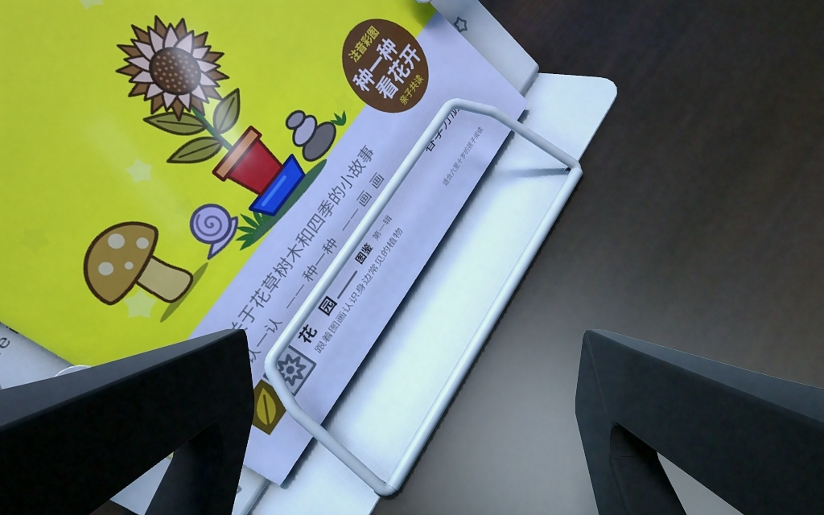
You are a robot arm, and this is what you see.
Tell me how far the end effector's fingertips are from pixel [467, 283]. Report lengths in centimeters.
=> 10.8 cm
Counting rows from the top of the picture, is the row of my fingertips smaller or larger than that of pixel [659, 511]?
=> smaller
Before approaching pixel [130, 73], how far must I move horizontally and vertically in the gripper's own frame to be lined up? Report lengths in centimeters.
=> 7.8 cm to the left / 3.5 cm up
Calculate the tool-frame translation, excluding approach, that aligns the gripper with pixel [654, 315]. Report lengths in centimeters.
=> 6.7 cm to the right / 2.7 cm down
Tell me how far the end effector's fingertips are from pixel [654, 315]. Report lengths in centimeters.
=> 10.0 cm
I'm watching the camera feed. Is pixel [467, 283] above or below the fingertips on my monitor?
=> above
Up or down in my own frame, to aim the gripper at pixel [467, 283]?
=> down
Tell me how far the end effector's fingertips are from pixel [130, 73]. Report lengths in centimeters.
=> 12.7 cm
